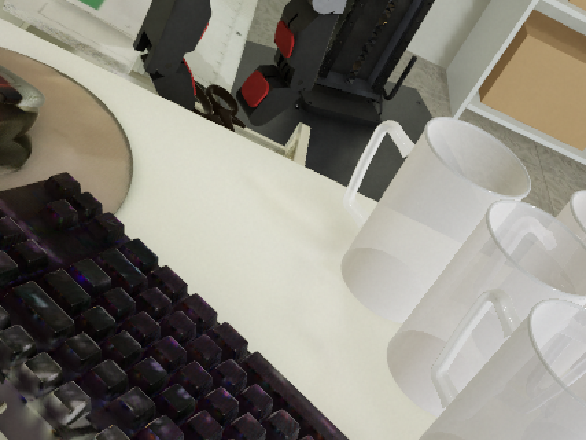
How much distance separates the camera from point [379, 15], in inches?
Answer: 57.9 in
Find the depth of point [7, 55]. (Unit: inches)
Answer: 23.7 in
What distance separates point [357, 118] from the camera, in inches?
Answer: 60.3 in
